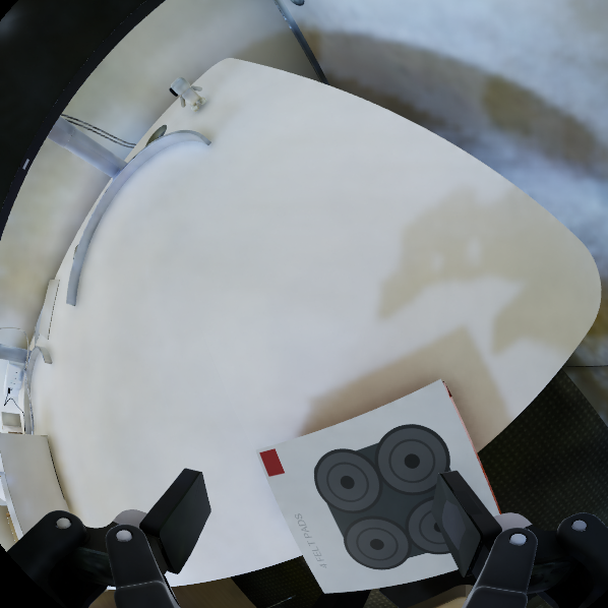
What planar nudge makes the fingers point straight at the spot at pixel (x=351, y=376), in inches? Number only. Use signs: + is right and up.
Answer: 0.8, 0.8
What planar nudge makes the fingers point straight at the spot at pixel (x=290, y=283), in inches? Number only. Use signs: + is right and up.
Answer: -1.0, 3.5
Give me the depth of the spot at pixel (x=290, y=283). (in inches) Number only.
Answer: 9.1
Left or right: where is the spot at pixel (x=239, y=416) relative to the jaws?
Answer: left
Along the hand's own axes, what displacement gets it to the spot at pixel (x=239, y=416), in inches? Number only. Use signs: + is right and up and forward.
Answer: -2.7, -0.9, 4.7
